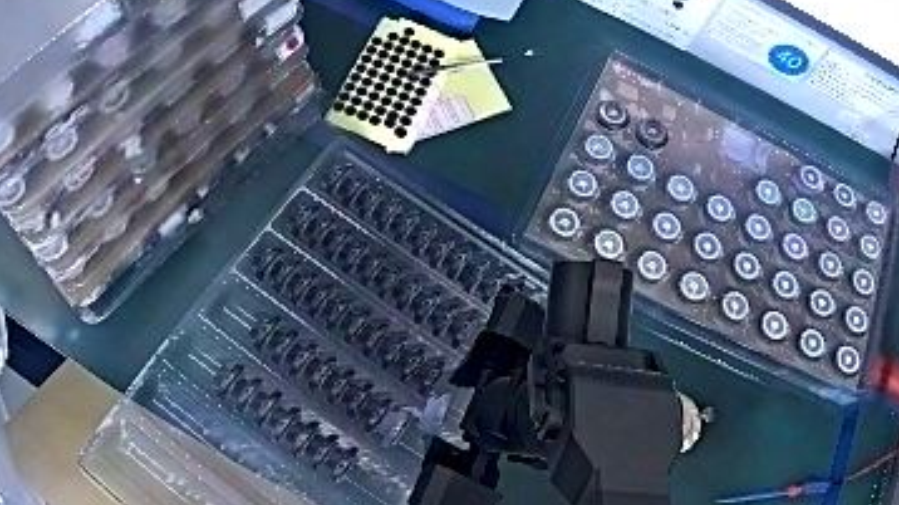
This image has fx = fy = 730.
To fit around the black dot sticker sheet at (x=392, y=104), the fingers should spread 99 millimeters.
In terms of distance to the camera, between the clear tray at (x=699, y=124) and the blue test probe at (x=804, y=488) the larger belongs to the clear tray.
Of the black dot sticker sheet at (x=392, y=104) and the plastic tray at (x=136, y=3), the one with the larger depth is the black dot sticker sheet.
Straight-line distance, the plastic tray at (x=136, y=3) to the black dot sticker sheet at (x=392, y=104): 369 millimeters.
